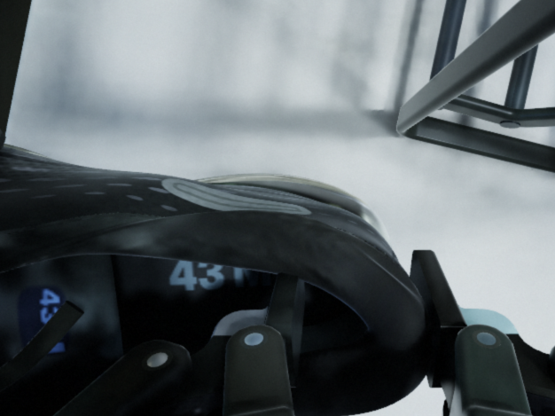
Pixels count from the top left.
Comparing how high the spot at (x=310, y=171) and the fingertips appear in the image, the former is higher.
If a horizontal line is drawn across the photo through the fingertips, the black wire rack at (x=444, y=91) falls above it.
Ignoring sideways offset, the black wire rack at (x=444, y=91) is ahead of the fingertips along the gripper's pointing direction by 0.047 m.
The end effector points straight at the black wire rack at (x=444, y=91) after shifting 0.034 m to the right and 0.051 m up.
